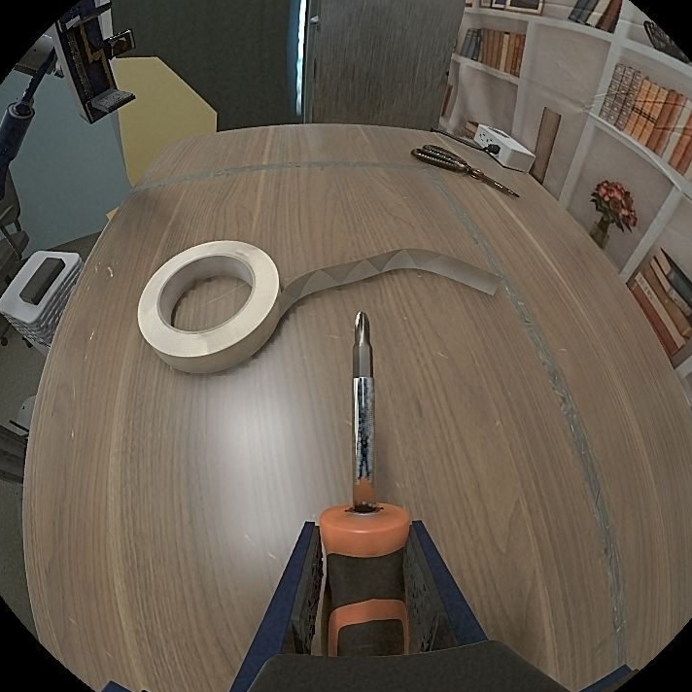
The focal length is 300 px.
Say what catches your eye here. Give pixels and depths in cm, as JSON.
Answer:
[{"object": "scissors", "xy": [438, 157], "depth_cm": 41.4}, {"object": "white power strip", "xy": [500, 143], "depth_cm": 44.5}, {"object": "white masking tape", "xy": [244, 336], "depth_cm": 18.9}]

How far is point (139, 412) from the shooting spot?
7.01 inches

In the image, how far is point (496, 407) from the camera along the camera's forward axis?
201 millimetres

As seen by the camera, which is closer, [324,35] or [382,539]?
[382,539]

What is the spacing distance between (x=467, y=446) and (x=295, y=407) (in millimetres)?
119

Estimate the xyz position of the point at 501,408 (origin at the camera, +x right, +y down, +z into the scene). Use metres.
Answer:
(0.116, 0.047, 0.201)

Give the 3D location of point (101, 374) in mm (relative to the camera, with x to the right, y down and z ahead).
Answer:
(-199, 24, 188)

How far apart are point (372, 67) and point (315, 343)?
1789mm

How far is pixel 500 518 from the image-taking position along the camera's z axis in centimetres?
15.8

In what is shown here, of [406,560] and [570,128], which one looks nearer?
[406,560]

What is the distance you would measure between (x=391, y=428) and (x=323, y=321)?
0.313ft

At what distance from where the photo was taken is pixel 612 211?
300mm

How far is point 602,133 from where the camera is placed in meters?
0.258

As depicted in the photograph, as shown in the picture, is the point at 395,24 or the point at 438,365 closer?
the point at 438,365

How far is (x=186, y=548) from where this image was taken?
0.136 meters

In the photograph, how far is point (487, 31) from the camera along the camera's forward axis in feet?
1.158

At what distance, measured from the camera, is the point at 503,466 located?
0.178 m

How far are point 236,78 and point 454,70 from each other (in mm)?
1205
